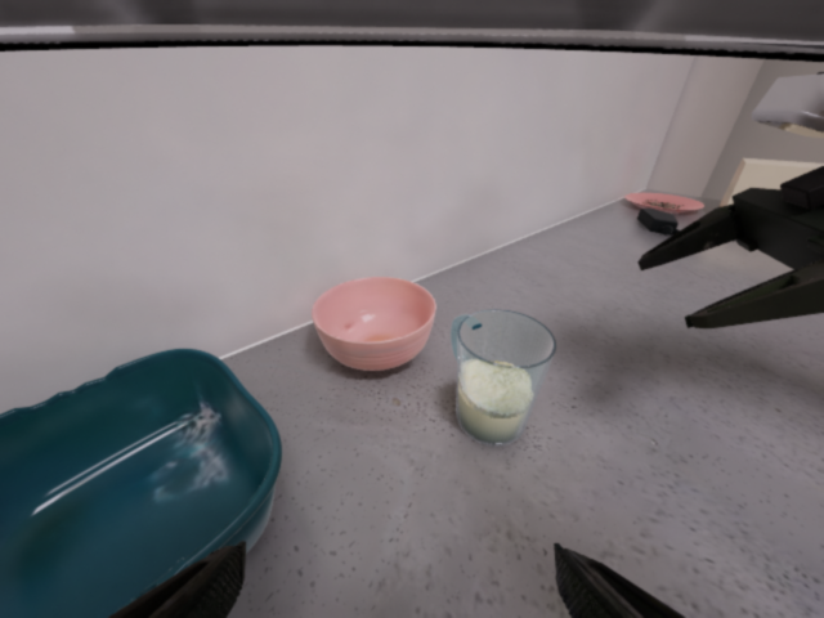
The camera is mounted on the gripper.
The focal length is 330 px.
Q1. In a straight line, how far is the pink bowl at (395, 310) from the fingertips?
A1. 0.378 metres.

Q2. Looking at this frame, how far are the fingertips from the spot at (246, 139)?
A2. 0.391 metres.

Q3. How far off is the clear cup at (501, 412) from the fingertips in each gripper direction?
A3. Right by 0.080 metres / up by 0.012 metres / forward by 0.186 metres.

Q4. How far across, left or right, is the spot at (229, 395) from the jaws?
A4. Left by 0.164 metres.

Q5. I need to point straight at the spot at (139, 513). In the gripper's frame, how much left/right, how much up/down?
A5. Left by 0.212 metres / down by 0.063 metres.

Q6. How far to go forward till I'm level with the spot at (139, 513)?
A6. 0.175 metres.

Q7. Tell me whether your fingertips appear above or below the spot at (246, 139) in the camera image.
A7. Below.

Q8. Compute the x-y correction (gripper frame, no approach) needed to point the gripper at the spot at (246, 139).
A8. Left by 0.169 metres / up by 0.284 metres.

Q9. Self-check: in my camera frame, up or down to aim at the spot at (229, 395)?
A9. Up.

